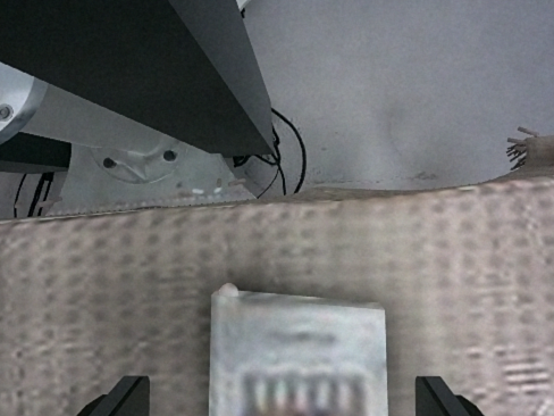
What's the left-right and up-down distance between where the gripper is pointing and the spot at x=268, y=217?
left 8 mm, up 55 mm
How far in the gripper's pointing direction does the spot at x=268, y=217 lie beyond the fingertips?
around 34 mm
